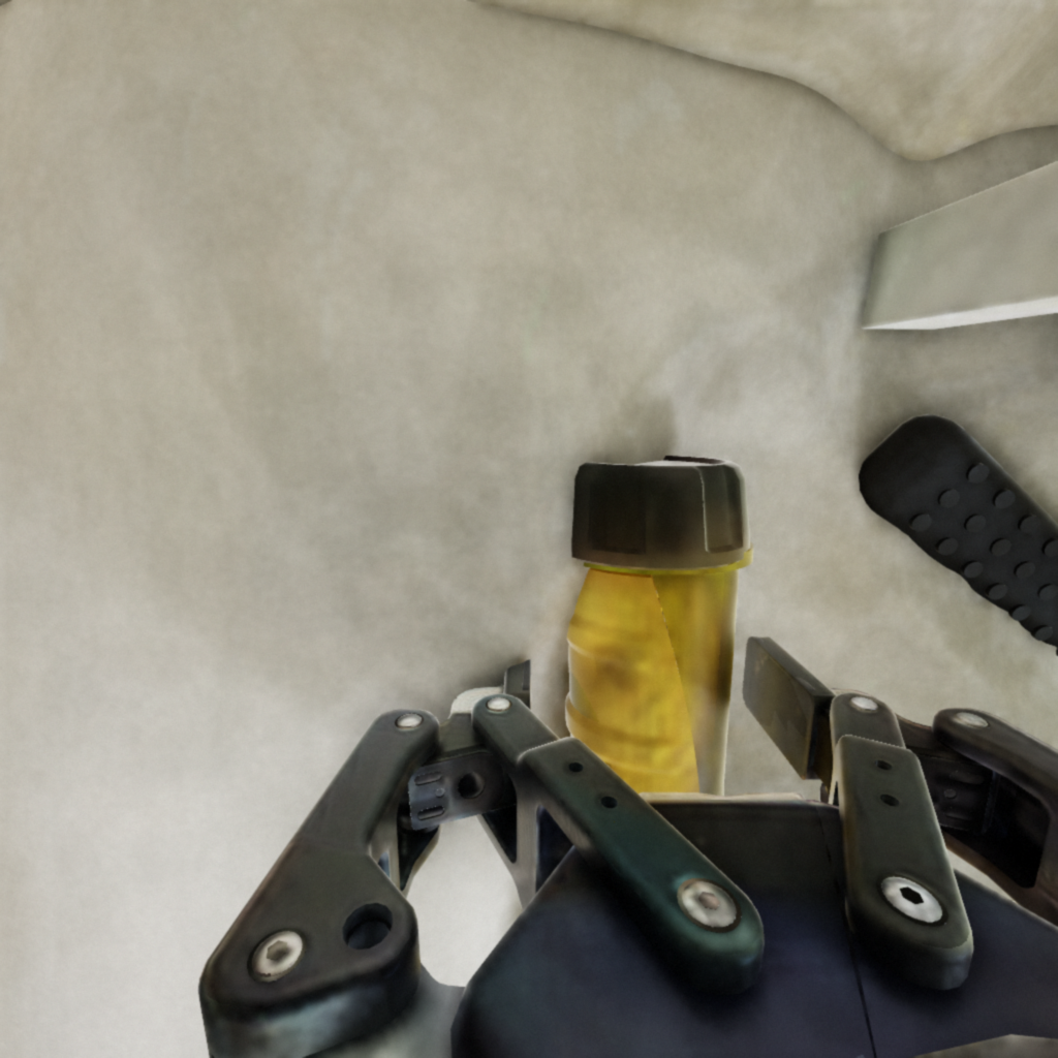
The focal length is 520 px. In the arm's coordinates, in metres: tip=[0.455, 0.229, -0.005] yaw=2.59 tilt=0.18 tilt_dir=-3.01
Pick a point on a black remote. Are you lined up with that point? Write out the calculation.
Black remote: pixel (922, 499)
Spot straight below the gripper: (629, 655)
Error right in the image ≈ 0.113 m
Error up in the image ≈ 0.049 m
Image right, in the arm's axes = (cos(yaw), sin(yaw)) = (cos(2.59), sin(2.59)) = (-0.852, 0.524)
Image up, in the arm's axes = (-sin(yaw), cos(yaw)) = (-0.524, -0.852)
Move = error right × image right + error up × image up = 0.113 × (-0.852, 0.524) + 0.049 × (-0.524, -0.852) = (-0.122, 0.017) m
New position = tip + move = (0.455, 0.229) + (-0.122, 0.017) = (0.333, 0.246) m
Length of the move = √((-0.122)² + 0.017²) = 0.123 m
Lined up (within 0.02 m)? 0.123 ≥ 0.02, so no
